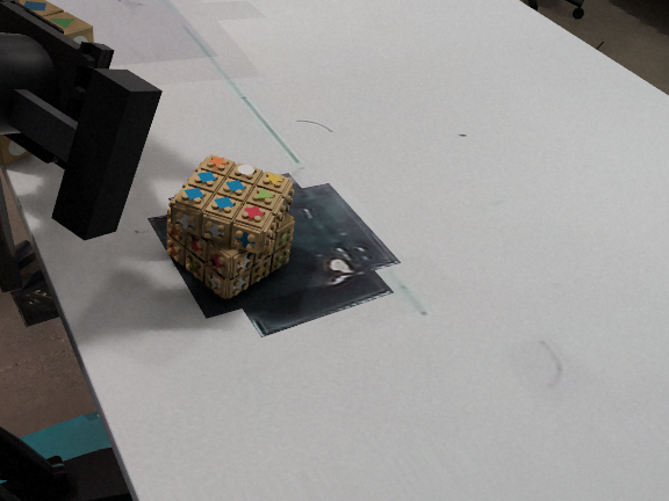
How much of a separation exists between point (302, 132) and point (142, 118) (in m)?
0.267

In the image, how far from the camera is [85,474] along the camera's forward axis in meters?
1.035

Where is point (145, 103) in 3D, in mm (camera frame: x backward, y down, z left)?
(-345, -77, 99)

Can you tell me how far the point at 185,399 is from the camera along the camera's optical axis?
1.229 ft

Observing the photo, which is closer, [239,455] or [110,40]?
[239,455]

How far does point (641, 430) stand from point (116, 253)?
36.6 cm

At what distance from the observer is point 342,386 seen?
400 mm

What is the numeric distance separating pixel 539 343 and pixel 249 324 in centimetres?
20.3

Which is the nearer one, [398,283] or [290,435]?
[290,435]

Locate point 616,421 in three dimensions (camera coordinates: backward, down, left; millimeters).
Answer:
(-417, 111, -182)

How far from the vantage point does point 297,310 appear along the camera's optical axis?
17.31 inches

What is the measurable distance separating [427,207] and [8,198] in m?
1.327

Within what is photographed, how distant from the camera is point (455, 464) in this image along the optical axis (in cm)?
37.3

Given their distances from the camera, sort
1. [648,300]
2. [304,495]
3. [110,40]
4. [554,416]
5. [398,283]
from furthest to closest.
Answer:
[110,40], [648,300], [398,283], [554,416], [304,495]

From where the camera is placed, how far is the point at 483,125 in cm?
67.7

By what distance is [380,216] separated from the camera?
1.745ft

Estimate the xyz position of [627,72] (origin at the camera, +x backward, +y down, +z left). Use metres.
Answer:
(-0.857, -0.238, -0.391)

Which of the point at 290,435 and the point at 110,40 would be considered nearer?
the point at 290,435

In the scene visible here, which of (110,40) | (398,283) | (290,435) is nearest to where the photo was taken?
(290,435)

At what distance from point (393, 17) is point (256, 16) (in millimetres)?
186

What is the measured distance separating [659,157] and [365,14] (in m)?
0.398

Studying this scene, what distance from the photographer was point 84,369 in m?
0.384

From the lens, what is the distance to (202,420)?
1.203 feet
